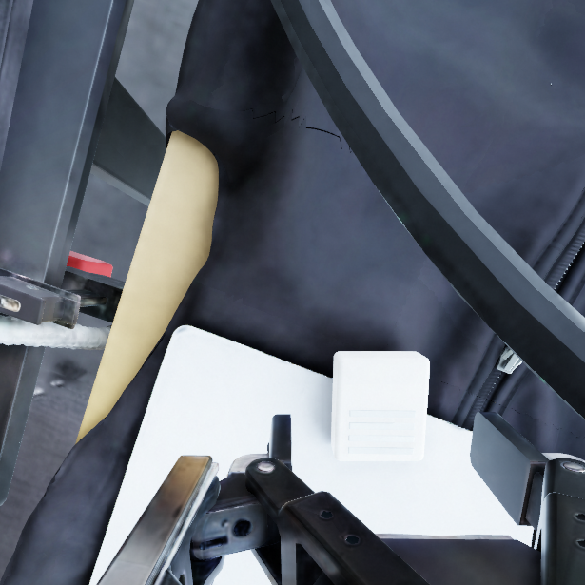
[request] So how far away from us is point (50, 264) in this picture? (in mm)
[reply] Point (50, 264) sits about 240 mm away.
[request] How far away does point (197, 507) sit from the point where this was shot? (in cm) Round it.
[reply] I'd estimate 9 cm.
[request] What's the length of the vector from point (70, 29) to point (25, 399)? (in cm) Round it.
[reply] My estimate is 20 cm.
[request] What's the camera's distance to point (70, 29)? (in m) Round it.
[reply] The depth is 0.24 m.
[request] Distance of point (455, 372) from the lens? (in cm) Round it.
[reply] About 22 cm from the camera.
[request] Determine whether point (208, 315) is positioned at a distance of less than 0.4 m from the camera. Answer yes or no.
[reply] yes
